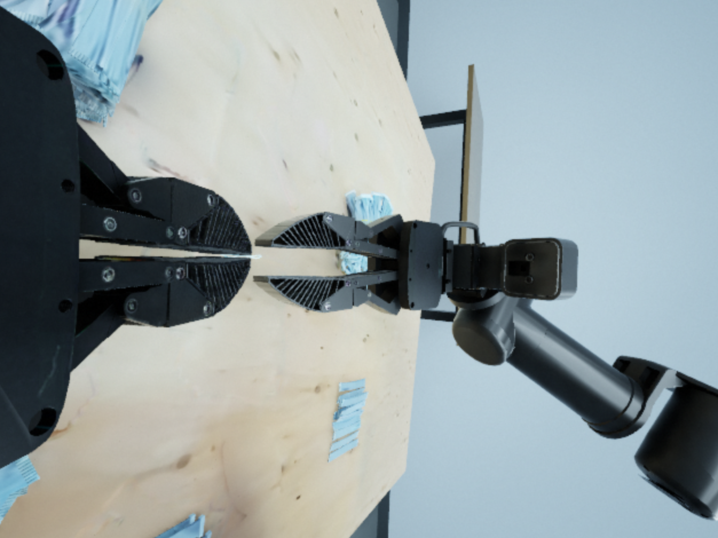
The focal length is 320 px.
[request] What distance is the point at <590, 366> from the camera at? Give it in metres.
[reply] 0.379
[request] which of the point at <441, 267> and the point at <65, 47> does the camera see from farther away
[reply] point at <441, 267>
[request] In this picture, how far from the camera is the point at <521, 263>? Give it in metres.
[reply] 0.265
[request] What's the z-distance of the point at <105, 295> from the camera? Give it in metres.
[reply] 0.103
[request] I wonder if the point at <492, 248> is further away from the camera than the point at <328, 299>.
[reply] Yes
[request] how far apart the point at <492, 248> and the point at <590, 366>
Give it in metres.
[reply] 0.224
